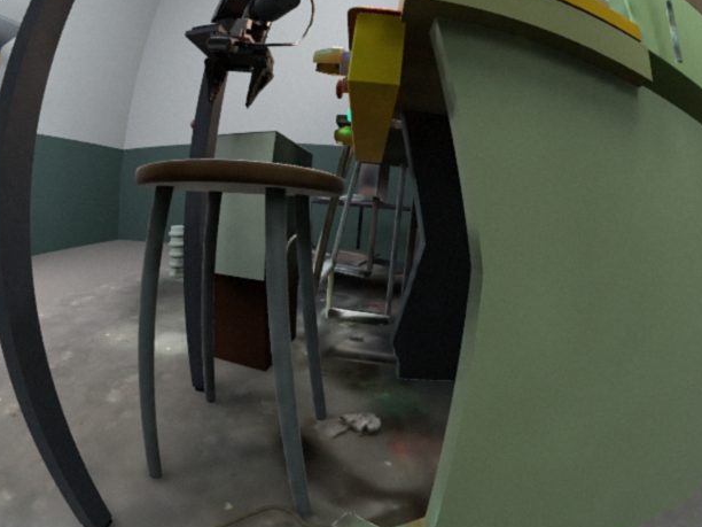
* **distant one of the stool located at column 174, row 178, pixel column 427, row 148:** Pixel column 427, row 148.
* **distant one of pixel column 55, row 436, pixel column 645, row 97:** Pixel column 645, row 97.
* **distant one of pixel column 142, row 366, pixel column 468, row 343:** Pixel column 142, row 366.
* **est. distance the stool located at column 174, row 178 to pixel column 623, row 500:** 0.74 m.
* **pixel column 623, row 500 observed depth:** 0.26 m.
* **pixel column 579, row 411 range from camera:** 0.30 m.
